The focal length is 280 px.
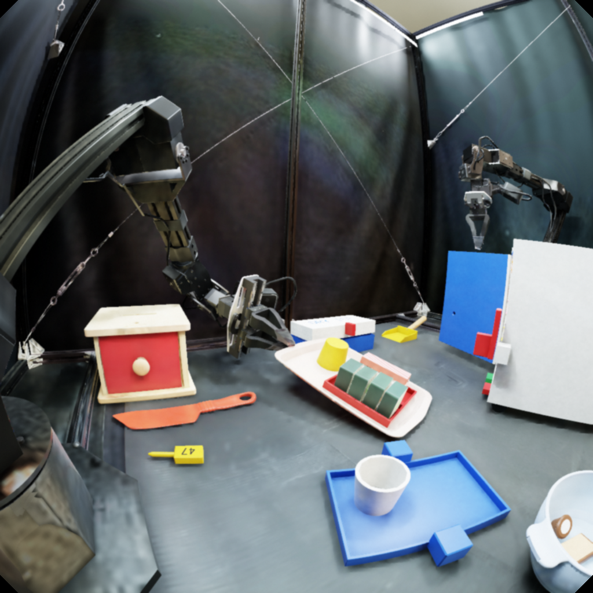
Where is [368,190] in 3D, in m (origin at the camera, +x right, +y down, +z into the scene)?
(0.216, -0.317, 0.782)

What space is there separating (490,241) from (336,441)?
0.843 meters

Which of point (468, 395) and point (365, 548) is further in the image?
point (468, 395)

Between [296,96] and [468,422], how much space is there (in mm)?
760

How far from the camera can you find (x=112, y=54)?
346 mm

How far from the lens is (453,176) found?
2.748 ft

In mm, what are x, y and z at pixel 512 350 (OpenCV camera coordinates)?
(292, 73, 295)

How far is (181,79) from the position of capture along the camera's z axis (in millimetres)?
448

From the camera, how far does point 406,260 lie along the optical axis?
3.045 feet

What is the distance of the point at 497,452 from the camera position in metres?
0.232

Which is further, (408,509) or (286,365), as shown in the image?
(286,365)

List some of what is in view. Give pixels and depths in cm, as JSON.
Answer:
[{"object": "yellow cup", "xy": [337, 347], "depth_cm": 40.6}, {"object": "dish", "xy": [350, 400], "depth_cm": 33.4}, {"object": "wooden drawer box", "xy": [156, 317], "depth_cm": 37.5}, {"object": "serving tray", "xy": [296, 355], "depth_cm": 43.0}, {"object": "blue tray", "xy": [449, 484], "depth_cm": 19.8}]

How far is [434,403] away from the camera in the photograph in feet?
1.199

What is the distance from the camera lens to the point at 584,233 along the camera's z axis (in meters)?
0.485

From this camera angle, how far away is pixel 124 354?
32.5 cm

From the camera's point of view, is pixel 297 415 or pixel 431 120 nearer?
pixel 297 415

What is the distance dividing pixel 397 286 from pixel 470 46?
3.458 ft

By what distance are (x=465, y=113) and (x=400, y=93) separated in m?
0.256
